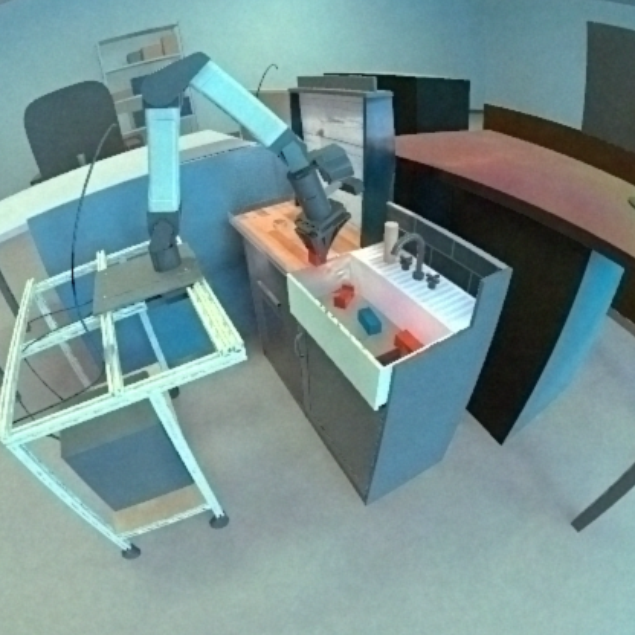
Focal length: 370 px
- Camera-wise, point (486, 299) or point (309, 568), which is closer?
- Of point (486, 299) and point (309, 568), the one in front from the camera's view is point (486, 299).
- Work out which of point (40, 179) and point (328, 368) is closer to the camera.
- Of the two, point (40, 179) and point (328, 368), the one nearest the camera is point (328, 368).
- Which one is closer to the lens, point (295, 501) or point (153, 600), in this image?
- In the depth comparison of point (295, 501) and point (153, 600), the closer one is point (153, 600).
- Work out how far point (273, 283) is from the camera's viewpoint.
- The distance between the lens and point (273, 283) is 98.2 centimetres.
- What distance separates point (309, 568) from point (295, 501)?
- Point (309, 568) and point (295, 501) are 19.8 centimetres apart.
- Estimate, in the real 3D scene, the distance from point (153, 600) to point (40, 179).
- Measured in 3D, the distance from point (153, 600) to point (40, 179) is 197.8 centimetres.
